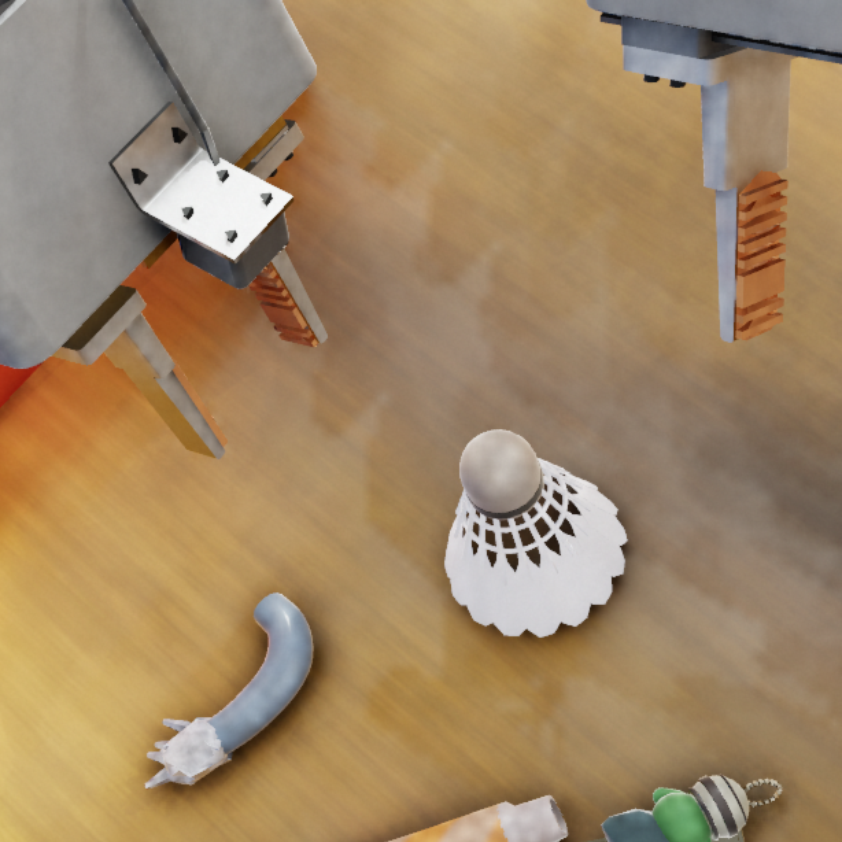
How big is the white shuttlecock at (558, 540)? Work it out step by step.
Real size ≈ 5.9 cm
Edges: (452, 524), (621, 550)
Size in the image = √((621 - 452)² + (550 - 524)²) = 171 px
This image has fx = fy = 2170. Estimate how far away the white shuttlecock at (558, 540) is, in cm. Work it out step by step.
Distance = focal length × real size / size in the image = 2170 × 5.9 / 171 = 74.9 cm
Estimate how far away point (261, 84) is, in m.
0.641
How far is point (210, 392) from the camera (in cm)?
81.9
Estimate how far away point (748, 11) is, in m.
0.473
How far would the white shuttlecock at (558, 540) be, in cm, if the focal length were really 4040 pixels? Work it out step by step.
Distance = focal length × real size / size in the image = 4040 × 5.9 / 171 = 139.4 cm
